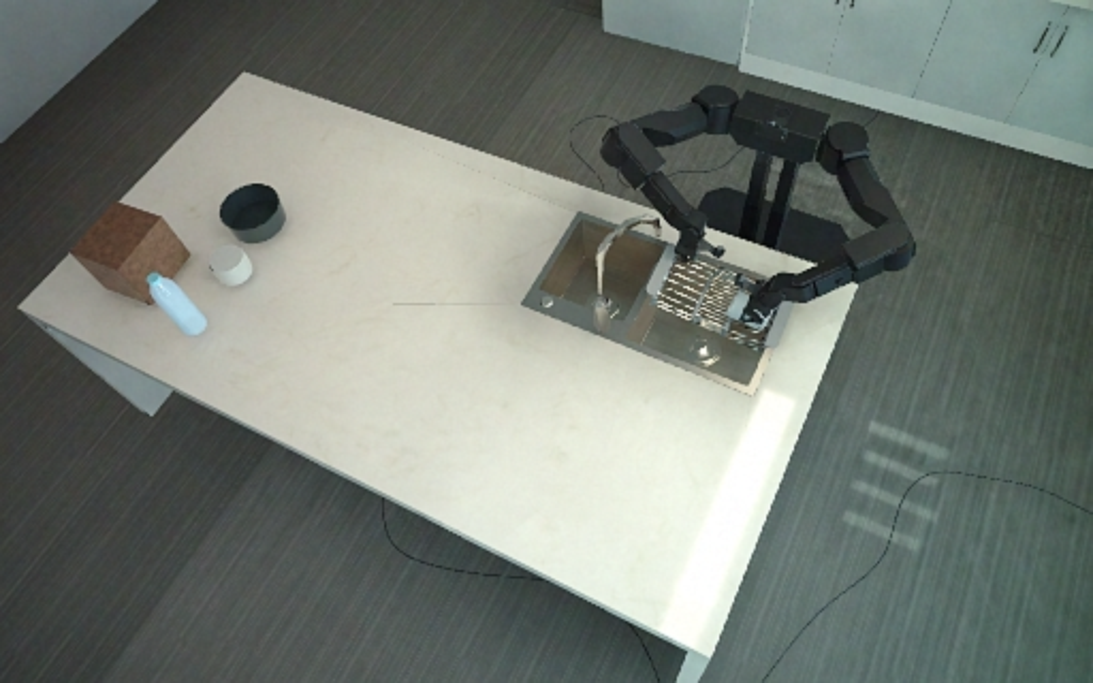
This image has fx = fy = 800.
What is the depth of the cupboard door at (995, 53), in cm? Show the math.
Physical span: about 40.3 cm
Opposite edges: (939, 30), (1032, 68)
Span in pixels = sqrt((1032 - 939)^2 + (68 - 30)^2) = 100 px
Distance = focal length * physical span / span in pixels = 800 * 40.3 / 100 = 322.4 cm
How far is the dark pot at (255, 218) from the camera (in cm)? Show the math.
Physical span: about 19.5 cm
Opposite edges: (226, 227), (279, 200)
Span in pixels = sqrt((279 - 226)^2 + (227 - 200)^2) = 59 px
Distance = focal length * physical span / span in pixels = 800 * 19.5 / 59 = 264.4 cm
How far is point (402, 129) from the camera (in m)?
2.888
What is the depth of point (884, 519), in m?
2.820
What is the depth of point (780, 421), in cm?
219.3
